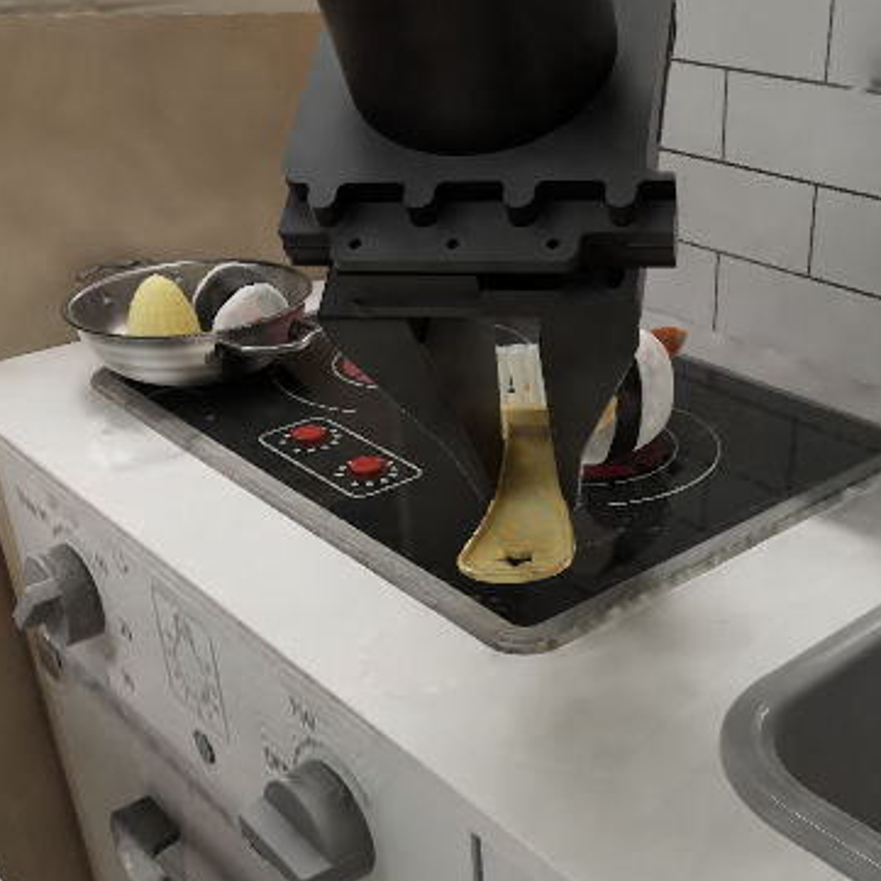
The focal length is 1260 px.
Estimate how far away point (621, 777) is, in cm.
29.7
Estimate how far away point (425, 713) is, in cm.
31.9
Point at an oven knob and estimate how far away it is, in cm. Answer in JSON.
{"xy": [325, 818], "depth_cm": 35.1}
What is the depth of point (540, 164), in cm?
24.5
